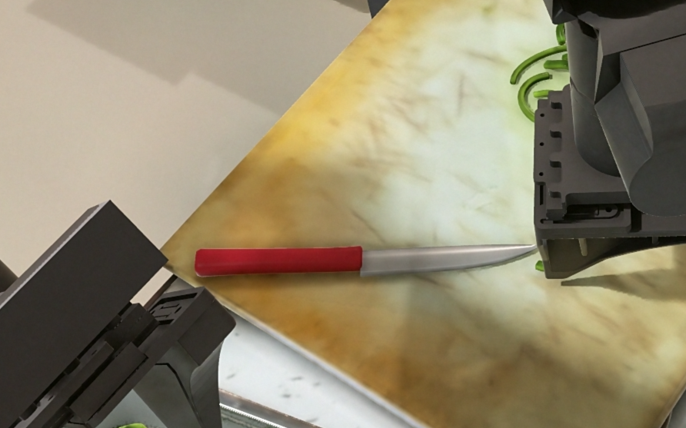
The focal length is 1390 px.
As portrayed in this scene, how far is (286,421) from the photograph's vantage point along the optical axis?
742 mm

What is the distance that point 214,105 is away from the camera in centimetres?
233.5

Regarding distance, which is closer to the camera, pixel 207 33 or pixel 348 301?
pixel 348 301

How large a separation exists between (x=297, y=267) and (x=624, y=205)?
0.707 ft

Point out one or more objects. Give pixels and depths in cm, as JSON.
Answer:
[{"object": "red handled knife", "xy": [387, 265], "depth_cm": 84.1}]

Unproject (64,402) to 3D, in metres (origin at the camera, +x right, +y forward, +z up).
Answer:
(-0.088, 0.443, -0.060)

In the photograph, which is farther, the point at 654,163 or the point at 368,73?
the point at 368,73

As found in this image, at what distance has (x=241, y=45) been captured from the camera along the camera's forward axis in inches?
94.66

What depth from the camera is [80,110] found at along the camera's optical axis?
238.9cm

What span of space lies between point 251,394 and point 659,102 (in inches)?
13.40

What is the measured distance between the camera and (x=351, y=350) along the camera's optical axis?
0.816 metres

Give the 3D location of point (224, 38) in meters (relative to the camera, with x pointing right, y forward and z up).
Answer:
(-0.206, 2.422, 0.305)

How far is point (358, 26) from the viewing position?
2.376 m

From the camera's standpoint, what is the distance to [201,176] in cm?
225.0

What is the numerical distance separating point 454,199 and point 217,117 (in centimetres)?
148.6

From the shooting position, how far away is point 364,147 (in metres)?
0.901

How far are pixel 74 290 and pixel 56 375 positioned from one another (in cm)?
2.5

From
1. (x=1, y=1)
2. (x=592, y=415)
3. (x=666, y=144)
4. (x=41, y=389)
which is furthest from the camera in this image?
(x=1, y=1)
